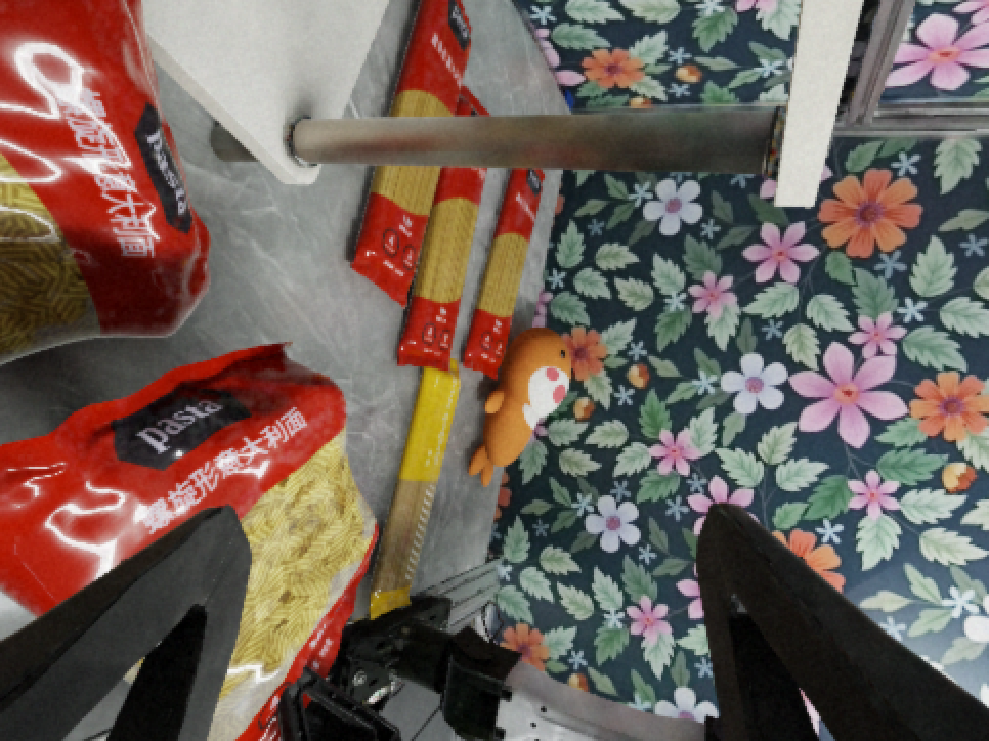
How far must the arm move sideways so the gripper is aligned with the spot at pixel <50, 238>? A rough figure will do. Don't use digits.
Twenty centimetres left.
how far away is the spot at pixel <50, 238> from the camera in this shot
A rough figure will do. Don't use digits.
Twenty-four centimetres.
